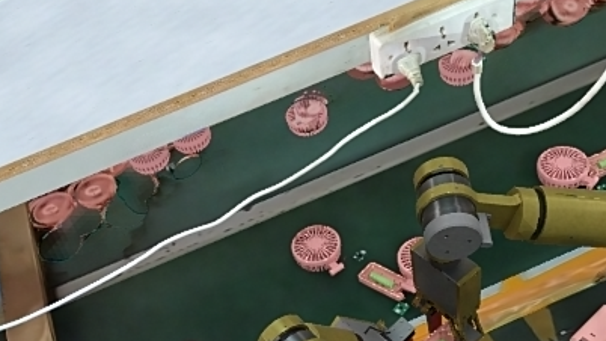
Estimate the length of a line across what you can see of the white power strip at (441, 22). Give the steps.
Physical size ~ 5.7 cm
Edge pixels: (434, 3), (453, 50)
Size in pixels = sqrt((453 - 434)**2 + (50 - 3)**2) = 51 px
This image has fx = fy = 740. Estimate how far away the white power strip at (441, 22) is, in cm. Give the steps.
Distance from the camera = focal length * physical size / size in pixels = 740 * 5.7 / 51 = 82.7 cm
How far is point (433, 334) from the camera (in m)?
1.150
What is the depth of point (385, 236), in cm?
142.7
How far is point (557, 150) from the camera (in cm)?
142.1
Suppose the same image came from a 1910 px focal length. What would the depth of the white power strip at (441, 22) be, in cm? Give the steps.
Distance from the camera = focal length * physical size / size in pixels = 1910 * 5.7 / 51 = 213.5 cm
